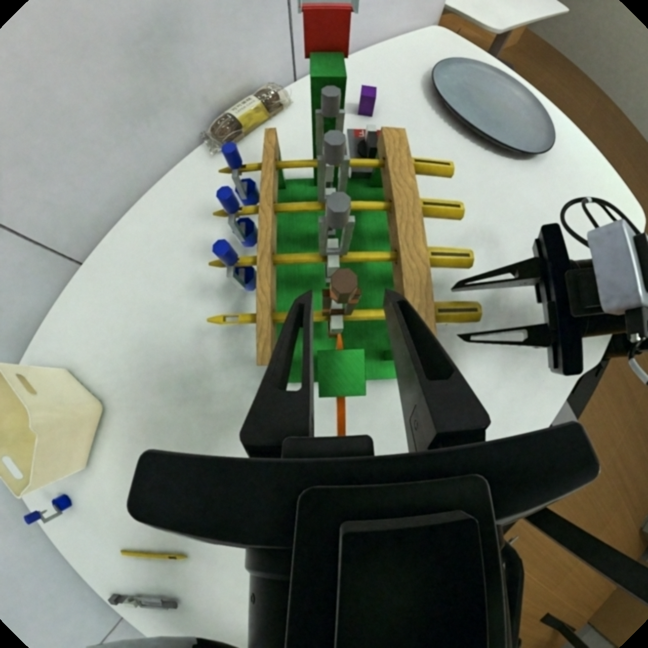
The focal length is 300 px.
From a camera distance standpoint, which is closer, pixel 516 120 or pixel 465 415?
pixel 465 415

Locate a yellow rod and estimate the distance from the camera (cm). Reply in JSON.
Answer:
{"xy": [437, 254], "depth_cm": 21.4}

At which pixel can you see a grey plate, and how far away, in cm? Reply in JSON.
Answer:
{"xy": [511, 118], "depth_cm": 33.8}

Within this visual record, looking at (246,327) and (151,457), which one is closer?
(151,457)

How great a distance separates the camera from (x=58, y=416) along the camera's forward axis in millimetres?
205

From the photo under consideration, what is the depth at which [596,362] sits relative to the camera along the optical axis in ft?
0.977

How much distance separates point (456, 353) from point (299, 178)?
257mm

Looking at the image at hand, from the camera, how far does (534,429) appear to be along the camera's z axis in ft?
0.942

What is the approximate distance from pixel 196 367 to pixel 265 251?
159 mm

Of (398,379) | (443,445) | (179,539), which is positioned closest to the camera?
(443,445)

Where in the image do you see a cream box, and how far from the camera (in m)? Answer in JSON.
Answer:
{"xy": [37, 439], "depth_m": 0.175}

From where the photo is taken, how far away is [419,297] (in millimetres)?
203

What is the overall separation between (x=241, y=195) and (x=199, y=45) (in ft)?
0.626

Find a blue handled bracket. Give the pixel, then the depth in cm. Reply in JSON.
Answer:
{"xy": [59, 502], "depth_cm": 24.3}

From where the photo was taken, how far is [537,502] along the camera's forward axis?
1.61 inches

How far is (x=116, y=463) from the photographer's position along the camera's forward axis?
0.909 ft

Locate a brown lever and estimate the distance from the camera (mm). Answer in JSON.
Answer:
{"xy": [346, 289], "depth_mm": 134}

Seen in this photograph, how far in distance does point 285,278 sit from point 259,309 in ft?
0.337

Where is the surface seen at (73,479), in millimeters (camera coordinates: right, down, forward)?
(-341, 211, 271)

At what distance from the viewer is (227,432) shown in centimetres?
28.6

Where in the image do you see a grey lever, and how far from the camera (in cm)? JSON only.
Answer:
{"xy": [334, 211], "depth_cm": 13.9}

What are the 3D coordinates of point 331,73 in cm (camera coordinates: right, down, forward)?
(0.5, -17.6, 16.1)

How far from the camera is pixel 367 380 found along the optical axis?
294 millimetres
